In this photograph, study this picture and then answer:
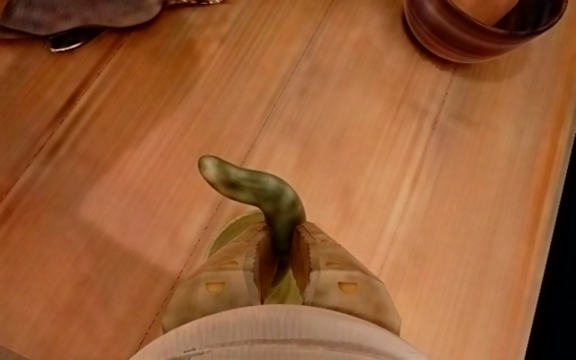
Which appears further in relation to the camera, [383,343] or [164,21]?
[164,21]

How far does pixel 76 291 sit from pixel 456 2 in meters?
0.397

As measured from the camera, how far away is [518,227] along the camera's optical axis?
1.257 feet

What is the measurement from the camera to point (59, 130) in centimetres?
33.3

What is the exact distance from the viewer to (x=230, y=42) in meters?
0.386

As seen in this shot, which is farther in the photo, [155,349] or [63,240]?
[63,240]

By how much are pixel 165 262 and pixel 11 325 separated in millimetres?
112

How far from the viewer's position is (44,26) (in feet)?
1.125

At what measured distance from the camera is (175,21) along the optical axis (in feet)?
1.253

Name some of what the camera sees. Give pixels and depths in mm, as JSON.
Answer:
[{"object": "green curved vegetable", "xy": [264, 191], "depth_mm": 181}]

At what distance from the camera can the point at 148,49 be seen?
0.369m

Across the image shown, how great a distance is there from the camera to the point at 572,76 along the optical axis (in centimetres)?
45.0

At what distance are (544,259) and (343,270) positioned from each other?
32.6 cm

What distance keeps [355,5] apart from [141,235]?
0.312 meters

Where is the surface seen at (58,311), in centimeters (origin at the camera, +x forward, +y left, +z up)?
(29.5, 16.7, -9.6)

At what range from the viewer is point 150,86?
0.358 m

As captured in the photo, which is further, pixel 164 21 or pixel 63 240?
pixel 164 21

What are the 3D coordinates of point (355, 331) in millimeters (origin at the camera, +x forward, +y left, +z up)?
(98, -16, -37)
